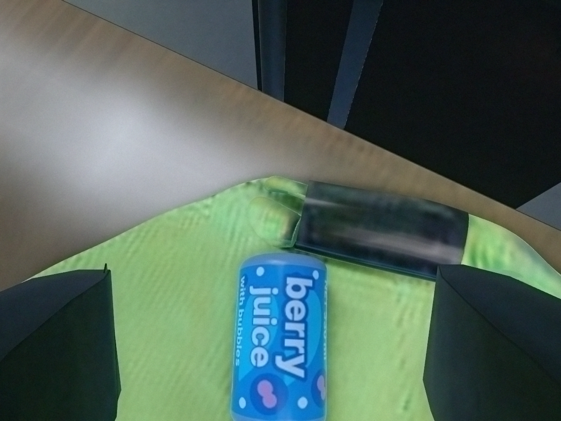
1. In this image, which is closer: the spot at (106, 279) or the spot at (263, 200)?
the spot at (106, 279)
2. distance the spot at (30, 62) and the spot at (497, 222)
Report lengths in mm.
153 mm
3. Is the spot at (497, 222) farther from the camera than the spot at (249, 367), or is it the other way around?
the spot at (497, 222)
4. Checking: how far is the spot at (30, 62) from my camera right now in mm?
139 mm
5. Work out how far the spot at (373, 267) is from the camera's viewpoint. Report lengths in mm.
112 mm
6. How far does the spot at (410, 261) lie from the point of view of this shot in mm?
110 mm
